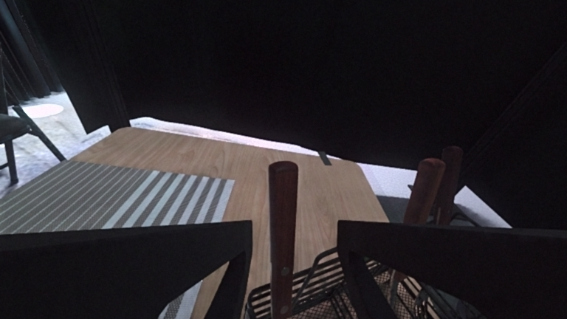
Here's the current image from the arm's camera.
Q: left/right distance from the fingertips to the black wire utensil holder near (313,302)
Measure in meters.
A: Right: 0.025 m.
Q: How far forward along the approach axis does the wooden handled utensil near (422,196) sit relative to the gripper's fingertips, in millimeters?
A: Around 48 mm.
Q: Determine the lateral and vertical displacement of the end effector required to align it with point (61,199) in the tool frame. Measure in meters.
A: Left: 0.328 m, down: 0.043 m.
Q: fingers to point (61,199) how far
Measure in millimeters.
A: Around 382 mm.
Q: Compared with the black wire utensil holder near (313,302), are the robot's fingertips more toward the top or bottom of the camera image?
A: Top.
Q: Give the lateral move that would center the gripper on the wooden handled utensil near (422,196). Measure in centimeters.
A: Right: 9.0 cm.
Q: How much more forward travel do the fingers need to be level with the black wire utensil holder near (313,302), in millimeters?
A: Around 99 mm.
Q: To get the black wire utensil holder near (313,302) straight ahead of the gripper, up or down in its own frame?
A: Down.
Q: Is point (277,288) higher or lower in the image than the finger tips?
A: Lower.
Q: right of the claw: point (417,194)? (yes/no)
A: Yes.
